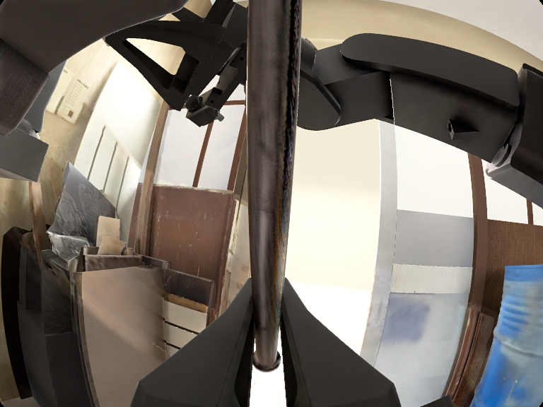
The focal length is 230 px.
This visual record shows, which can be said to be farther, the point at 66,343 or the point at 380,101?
the point at 66,343

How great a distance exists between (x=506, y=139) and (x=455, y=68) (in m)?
0.06

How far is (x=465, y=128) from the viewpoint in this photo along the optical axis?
12.2 cm

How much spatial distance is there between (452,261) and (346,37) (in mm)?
1352

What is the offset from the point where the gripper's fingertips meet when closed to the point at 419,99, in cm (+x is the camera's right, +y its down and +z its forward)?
(11.3, -11.8, 2.8)

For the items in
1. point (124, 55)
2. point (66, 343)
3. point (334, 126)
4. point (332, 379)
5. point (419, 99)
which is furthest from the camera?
point (66, 343)

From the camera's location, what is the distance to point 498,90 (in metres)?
0.09

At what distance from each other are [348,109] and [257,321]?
0.18 m

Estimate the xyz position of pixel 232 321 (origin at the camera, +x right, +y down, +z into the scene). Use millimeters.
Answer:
(-12, 37, 65)

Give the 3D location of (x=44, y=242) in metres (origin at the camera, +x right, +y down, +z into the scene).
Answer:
(-0.757, 0.129, 0.502)

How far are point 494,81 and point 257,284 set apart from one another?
19.3 centimetres

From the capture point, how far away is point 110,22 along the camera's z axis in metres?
0.05

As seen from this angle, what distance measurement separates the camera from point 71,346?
43.6 cm

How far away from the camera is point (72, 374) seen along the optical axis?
40.5cm

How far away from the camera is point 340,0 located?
121.9 centimetres

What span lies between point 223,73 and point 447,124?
0.617 feet

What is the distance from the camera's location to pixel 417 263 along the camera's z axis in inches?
32.69

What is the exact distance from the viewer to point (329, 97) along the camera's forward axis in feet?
0.56

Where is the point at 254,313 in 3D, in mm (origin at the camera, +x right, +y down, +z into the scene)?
(-7, 46, 90)

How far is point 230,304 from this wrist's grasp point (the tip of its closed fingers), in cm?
3.4

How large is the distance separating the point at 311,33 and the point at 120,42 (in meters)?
1.47

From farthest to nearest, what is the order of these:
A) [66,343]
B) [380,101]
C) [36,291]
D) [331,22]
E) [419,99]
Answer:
1. [331,22]
2. [36,291]
3. [66,343]
4. [380,101]
5. [419,99]

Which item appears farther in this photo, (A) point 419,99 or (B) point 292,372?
(A) point 419,99

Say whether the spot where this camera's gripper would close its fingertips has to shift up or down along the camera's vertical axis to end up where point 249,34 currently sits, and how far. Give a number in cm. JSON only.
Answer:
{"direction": "up", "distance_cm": 7.7}

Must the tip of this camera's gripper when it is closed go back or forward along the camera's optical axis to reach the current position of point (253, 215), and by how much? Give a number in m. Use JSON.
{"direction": "back", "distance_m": 0.045}

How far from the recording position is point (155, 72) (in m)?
0.12

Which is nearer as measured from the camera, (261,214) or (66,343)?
(261,214)
